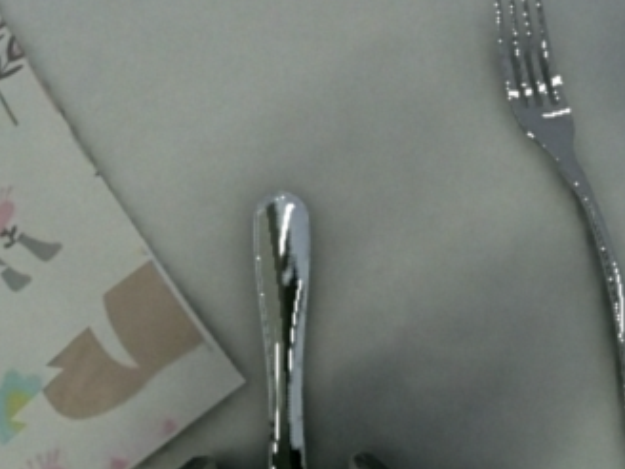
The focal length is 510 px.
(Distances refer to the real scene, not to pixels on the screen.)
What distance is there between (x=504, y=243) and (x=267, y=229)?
7.8 cm

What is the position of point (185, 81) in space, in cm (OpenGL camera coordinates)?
(-4.6, 5.8, -18.1)

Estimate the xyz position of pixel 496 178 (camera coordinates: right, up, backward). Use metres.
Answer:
(0.064, 0.021, -0.172)

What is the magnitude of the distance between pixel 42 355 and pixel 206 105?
102mm

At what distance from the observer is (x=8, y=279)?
0.505ft

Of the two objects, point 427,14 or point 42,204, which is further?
point 427,14

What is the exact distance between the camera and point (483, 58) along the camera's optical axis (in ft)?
0.62

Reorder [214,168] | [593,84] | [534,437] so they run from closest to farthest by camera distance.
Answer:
[534,437] → [214,168] → [593,84]

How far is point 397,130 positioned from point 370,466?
0.11m

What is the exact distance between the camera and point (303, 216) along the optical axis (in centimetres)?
15.9

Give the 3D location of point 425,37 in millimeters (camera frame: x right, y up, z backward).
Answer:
(44, 80, -191)

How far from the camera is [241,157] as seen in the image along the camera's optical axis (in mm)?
171

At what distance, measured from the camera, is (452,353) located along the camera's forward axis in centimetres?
15.2

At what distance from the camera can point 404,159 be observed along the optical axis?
0.566 ft

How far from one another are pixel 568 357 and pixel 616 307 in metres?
0.02

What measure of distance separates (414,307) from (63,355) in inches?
4.39

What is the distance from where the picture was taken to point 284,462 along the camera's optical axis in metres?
0.13

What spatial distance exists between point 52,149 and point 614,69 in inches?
9.07

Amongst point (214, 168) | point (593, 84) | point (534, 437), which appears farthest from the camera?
point (593, 84)

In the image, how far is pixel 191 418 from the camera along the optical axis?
0.452 ft

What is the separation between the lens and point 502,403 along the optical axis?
147mm

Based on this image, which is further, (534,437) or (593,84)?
(593,84)
